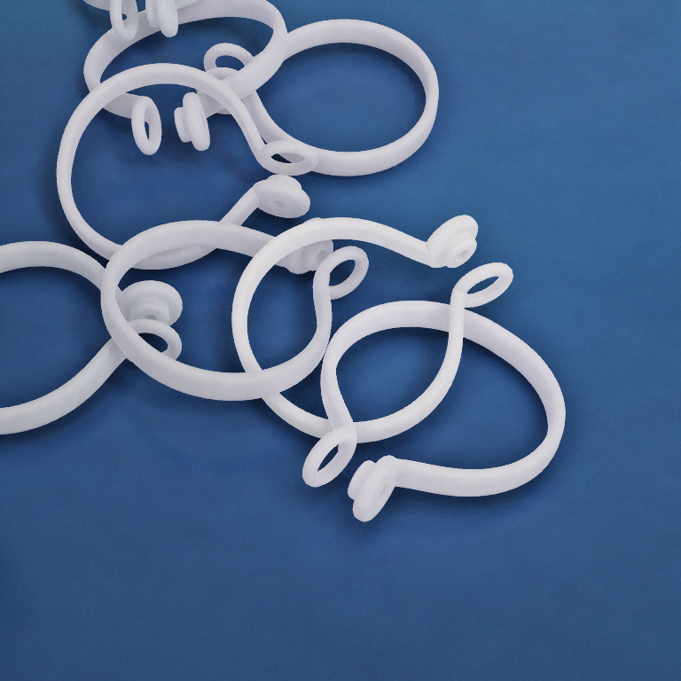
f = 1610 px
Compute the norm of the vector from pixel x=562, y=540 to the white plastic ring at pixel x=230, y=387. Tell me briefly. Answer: 67 mm
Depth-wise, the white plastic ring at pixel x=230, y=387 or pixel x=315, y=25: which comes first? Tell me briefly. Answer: the white plastic ring at pixel x=230, y=387
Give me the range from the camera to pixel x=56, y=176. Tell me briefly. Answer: Close to 358 mm.
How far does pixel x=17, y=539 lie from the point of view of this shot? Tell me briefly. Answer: 296 mm from the camera.
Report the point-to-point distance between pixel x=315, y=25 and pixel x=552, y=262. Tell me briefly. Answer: Estimated: 87 mm.
